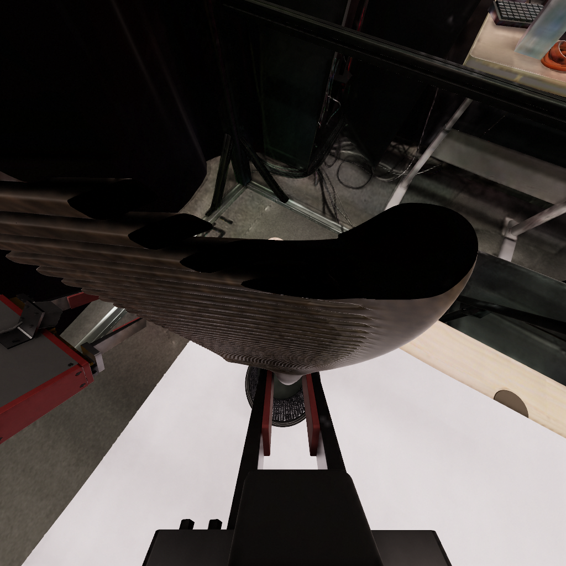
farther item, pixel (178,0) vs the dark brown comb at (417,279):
pixel (178,0)
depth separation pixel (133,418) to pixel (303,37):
0.298 m
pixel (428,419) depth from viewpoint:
0.288 m
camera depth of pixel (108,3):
0.538 m
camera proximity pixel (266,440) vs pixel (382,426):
pixel (266,440)
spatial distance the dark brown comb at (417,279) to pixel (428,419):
0.408 m
